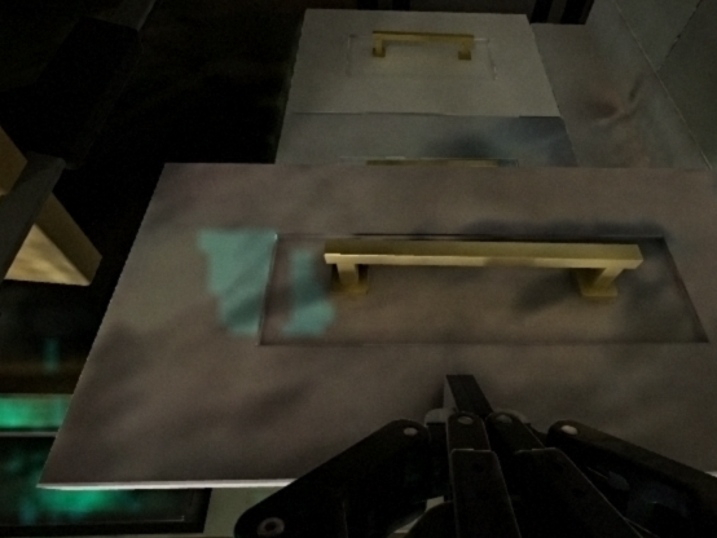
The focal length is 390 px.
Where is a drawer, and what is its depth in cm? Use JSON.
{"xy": [366, 47], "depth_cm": 59.9}
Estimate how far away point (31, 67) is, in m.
0.55
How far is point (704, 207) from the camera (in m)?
0.23
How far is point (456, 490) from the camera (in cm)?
8.4
